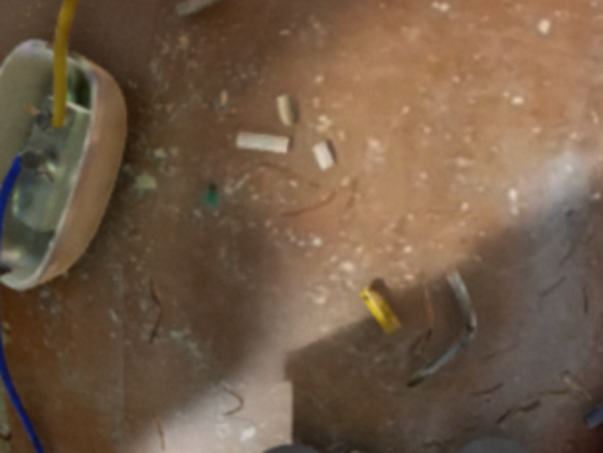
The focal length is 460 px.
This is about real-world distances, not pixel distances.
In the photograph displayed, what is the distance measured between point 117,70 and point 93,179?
0.036m

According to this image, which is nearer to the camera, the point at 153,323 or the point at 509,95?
the point at 509,95

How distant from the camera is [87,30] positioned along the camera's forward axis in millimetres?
121

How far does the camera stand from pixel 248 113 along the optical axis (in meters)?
0.116

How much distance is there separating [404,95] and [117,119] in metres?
0.072

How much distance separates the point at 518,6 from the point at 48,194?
0.441 feet

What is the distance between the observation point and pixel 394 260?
115 millimetres

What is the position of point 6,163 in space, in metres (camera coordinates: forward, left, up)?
(0.119, 0.090, 0.019)

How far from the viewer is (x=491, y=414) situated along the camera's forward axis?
0.116m

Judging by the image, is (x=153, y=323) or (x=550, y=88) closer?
(x=550, y=88)

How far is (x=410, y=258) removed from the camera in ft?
0.375

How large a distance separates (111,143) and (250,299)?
5.4 cm

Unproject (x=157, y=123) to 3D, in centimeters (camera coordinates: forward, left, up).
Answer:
(12.0, 4.0, 2.8)

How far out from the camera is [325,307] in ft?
0.390

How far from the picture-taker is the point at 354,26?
110mm

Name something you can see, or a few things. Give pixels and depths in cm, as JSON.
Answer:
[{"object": "yellow sleeve", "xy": [378, 301], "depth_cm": 11.2}]

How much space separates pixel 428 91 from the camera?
0.357 ft
